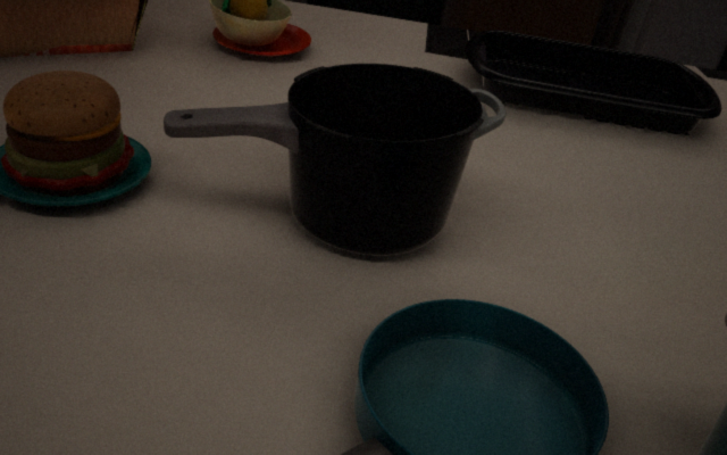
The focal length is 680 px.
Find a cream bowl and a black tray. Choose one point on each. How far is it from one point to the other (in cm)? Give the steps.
Cream bowl: at (249, 32), depth ≈ 65.4 cm
Black tray: at (644, 97), depth ≈ 71.3 cm
Offset in the image plane ≈ 41.0 cm
Depth offset = 71.3 − 65.4 = 5.9 cm
Total distance = √(offset in the image plane² + depth offset²) = √(41.0² + 5.9²) = 41.4 cm
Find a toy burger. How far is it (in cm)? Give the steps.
Pixel: (58, 124)
Edges: (67, 70), (67, 195)
Size in the image = 195 − 70 = 125 px
Actual size ≈ 7.7 cm
Distance = focal length × actual size / size in the image = 680 × 7.7 / 125 = 41.9 cm
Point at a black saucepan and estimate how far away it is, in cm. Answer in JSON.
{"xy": [393, 179], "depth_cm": 37.7}
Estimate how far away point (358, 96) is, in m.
0.464
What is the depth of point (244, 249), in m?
0.409
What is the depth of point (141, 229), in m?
0.413
